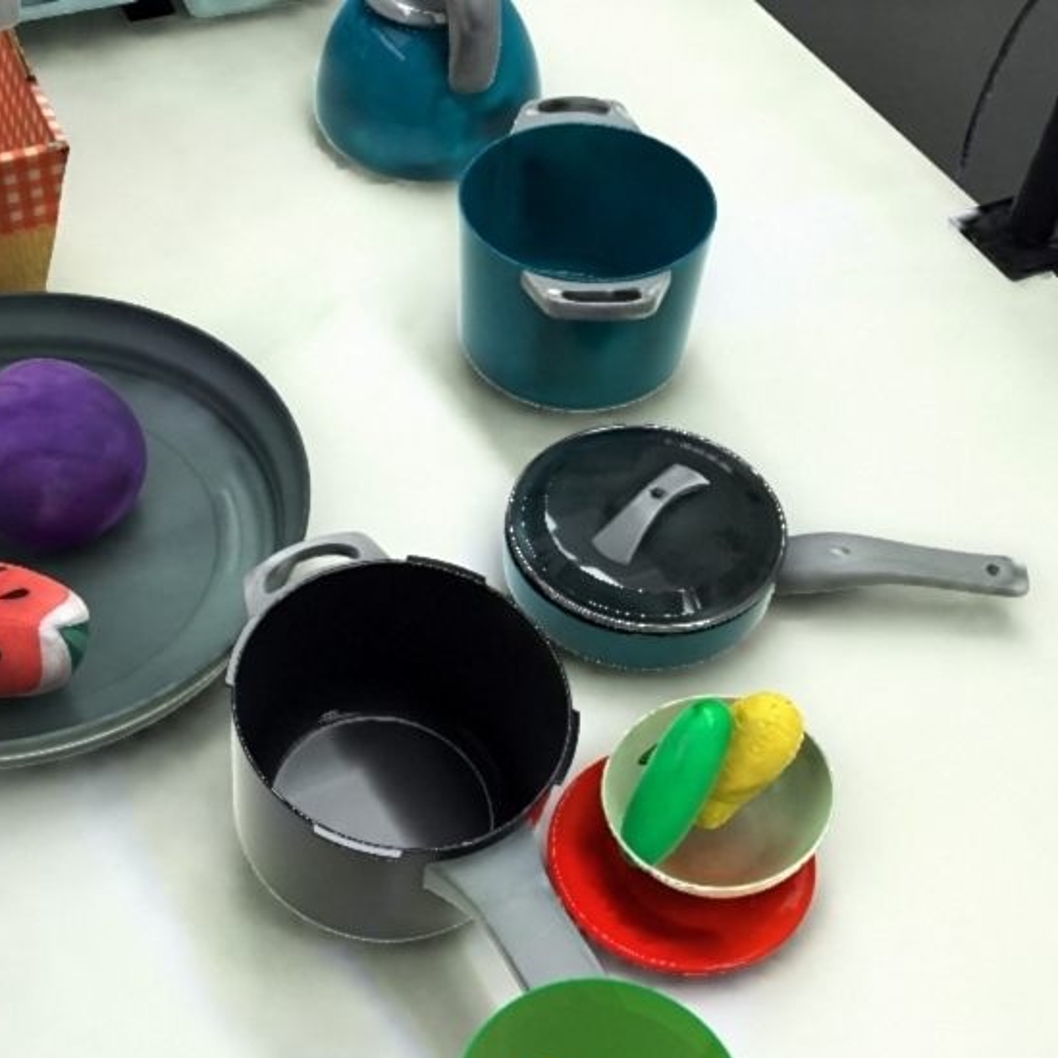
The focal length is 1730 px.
Prompt: From where this photo was taken, how far away is the black pot at (x=440, y=756)? Reply in plain English.
Response: Its depth is about 65.3 cm.

Prompt: From where this photo was taken, how far away is the cookware at (x=694, y=552)? Reply in plain English.
Response: Its depth is about 68.2 cm.

Prompt: From where this photo was taken, how far away is the purple toy fruit at (x=60, y=428)? Reply in plain English.
Response: Its depth is about 67.9 cm.

Prompt: From where this photo was taken, how far away is the teal pot at (x=592, y=241)? Reply in plain English.
Response: Its depth is about 83.7 cm.

Prompt: What's the end-to-end length of the teal pot at (x=592, y=241)? Reply in plain English.
Response: close to 15.2 cm

Prompt: Compared to 6 cm, is the cookware at (x=694, y=552) wider? Reply YES or NO.
Response: YES.

